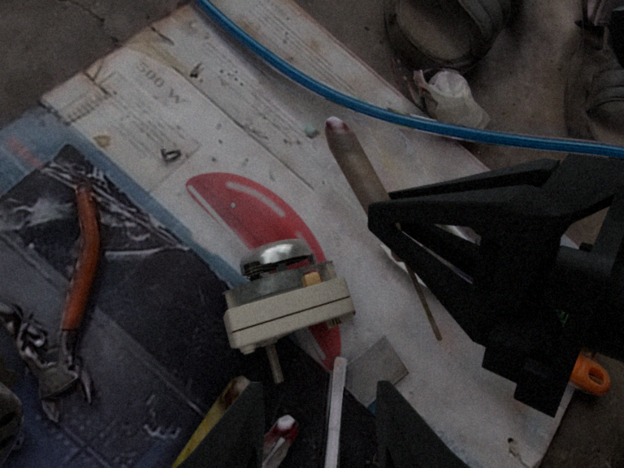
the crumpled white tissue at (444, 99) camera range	12.1 in
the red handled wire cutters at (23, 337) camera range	8.7 in
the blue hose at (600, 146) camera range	11.4 in
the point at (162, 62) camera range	11.4 in
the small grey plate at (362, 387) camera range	10.2 in
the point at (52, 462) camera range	8.5 in
